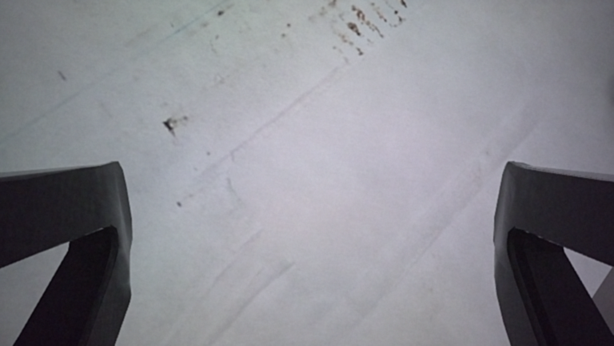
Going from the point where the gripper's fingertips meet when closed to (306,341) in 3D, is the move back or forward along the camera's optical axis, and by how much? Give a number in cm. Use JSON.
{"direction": "forward", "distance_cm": 18.6}

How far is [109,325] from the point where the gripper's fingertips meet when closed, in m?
0.04

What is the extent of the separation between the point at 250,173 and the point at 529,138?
0.20m

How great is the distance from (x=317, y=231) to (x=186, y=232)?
72 mm

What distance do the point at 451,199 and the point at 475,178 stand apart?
0.98 inches

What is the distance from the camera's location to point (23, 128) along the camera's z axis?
0.25 meters

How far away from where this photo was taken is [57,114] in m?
0.25

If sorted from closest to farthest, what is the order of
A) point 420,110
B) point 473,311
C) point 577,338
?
point 577,338 → point 473,311 → point 420,110

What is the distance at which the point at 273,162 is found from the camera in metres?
0.29

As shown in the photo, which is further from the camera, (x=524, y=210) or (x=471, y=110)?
(x=471, y=110)

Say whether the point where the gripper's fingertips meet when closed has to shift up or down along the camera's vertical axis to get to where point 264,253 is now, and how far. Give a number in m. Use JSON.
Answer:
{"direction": "down", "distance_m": 0.039}

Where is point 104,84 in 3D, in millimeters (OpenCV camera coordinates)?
(-106, -46, 265)

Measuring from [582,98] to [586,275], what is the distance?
0.436ft

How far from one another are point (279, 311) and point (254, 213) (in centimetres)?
5.4

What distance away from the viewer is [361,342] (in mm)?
279

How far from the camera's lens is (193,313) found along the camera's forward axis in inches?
9.98

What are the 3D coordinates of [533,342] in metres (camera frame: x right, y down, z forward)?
(0.030, 0.022, 0.066)

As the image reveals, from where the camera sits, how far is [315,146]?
0.30 meters

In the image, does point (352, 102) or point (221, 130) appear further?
point (352, 102)

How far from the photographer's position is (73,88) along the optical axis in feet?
0.85

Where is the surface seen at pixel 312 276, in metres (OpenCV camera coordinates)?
(0.003, 0.057, 0.278)

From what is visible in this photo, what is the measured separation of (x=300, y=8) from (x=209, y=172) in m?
0.12

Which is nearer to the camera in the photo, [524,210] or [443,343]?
[524,210]

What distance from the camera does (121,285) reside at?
7.7 centimetres

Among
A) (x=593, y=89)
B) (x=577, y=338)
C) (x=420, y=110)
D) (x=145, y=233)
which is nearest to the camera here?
(x=577, y=338)

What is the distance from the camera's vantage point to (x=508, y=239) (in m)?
0.07

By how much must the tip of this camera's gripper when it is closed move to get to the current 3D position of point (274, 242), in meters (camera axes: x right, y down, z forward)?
(-0.018, 0.033, 0.193)
